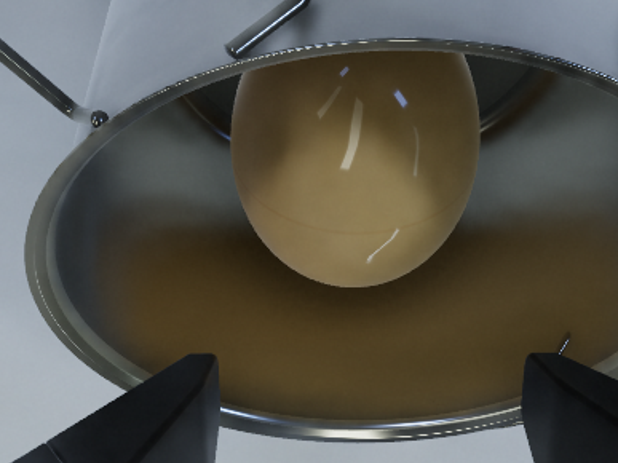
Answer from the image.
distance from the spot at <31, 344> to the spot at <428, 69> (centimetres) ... 18.8
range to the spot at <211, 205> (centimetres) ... 16.3
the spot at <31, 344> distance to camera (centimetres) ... 25.7
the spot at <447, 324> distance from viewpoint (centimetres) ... 15.4
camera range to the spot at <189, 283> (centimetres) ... 14.8
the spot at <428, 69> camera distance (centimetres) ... 11.9
